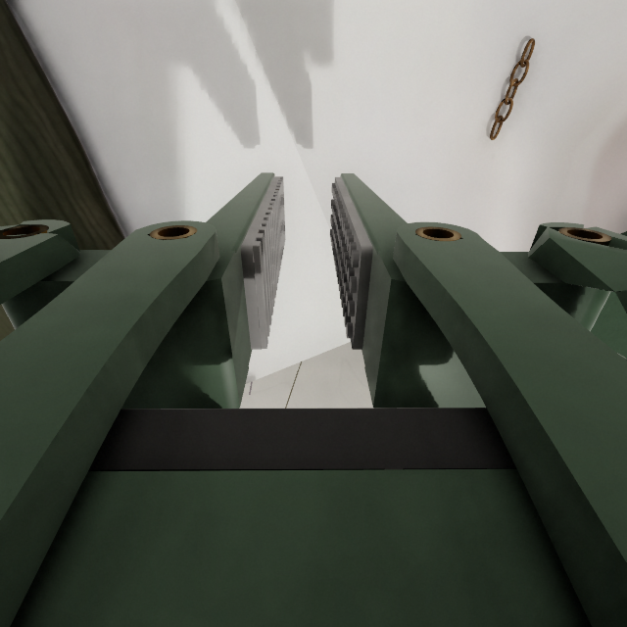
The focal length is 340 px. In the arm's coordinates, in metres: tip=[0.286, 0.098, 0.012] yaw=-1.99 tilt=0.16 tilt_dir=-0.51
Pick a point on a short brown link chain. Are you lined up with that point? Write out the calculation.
Short brown link chain: pixel (525, 63)
Where the gripper would land: (306, 199)
Gap right in the picture: about 0.096 m
Gap up in the picture: about 0.057 m
Picture right, in the arm's axes = (cos(yaw), sin(yaw)) = (cos(-1.99), sin(-1.99)) = (-0.407, -0.913)
Picture up, in the arm's axes = (-sin(yaw), cos(yaw)) = (0.913, -0.407)
Move = gap right * picture right + gap up * picture up = 0.096 * (-0.407, -0.913) + 0.057 * (0.913, -0.407) = (0.013, -0.111) m
Goal = tip + move = (0.286, 0.098) + (0.013, -0.111) = (0.299, -0.013) m
Distance to move = sqrt(0.013^2 + (-0.111)^2) = 0.112 m
Lined up (within 0.02 m)? 0.112 >= 0.02, so no
